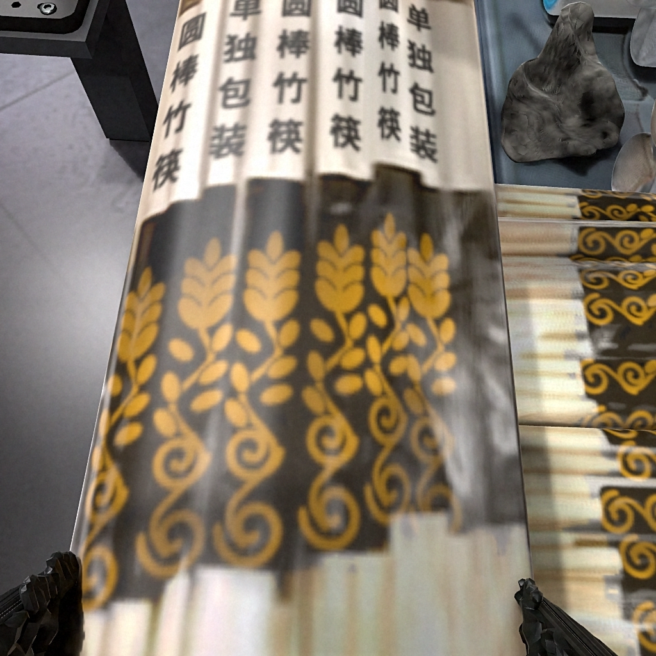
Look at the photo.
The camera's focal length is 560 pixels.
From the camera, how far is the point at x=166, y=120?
12.1 cm.
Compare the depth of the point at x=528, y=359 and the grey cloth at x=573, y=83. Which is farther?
The grey cloth at x=573, y=83.
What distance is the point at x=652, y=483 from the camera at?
14.8 cm.
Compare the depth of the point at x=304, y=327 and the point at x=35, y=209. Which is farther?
The point at x=35, y=209.
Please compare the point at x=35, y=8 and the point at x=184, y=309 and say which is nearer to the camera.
The point at x=184, y=309.
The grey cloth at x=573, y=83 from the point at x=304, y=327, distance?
29.2 cm.
